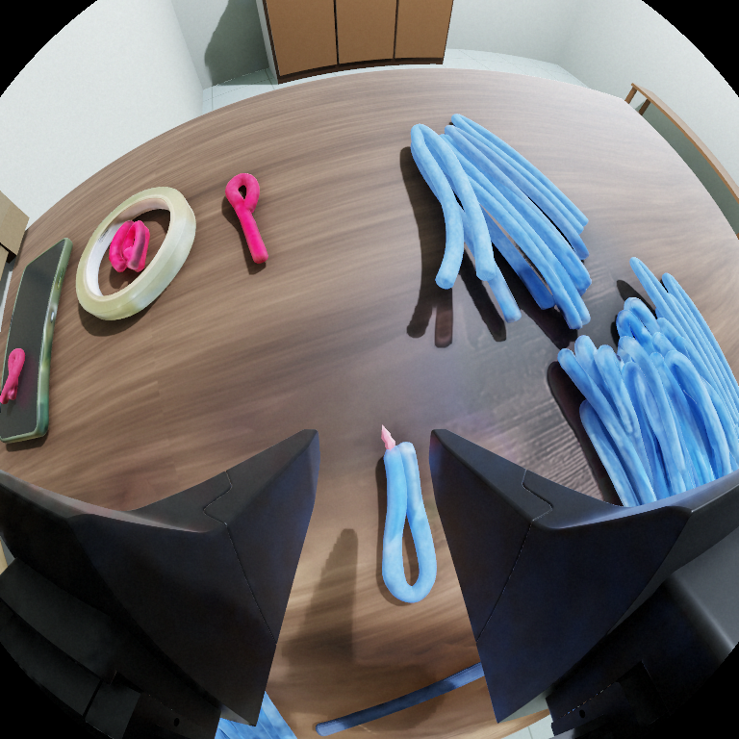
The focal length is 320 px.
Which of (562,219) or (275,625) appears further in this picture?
(562,219)

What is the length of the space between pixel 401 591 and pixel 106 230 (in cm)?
28.8

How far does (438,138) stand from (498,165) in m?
0.05

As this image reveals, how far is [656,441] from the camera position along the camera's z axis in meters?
0.12

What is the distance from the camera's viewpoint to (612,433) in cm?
12.4

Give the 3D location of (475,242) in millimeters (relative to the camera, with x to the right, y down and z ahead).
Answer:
(48, -58, 131)

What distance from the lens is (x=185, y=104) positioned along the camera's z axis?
37.99 inches

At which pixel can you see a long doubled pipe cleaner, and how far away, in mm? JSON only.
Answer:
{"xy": [456, 118], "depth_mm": 191}

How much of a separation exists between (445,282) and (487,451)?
8.8 cm

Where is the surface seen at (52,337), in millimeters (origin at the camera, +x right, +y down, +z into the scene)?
(-232, -24, 147)

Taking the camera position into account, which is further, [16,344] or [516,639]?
[16,344]

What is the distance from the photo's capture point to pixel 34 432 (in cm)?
12.1

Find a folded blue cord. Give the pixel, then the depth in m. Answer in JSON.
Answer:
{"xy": [397, 485], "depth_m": 0.123}

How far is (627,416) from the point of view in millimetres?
118

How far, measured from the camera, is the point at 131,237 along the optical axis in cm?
15.7

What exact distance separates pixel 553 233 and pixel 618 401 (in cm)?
9.9

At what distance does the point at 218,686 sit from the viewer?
2.5 cm

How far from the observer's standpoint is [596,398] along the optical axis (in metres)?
0.13

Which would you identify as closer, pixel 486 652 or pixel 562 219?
pixel 486 652
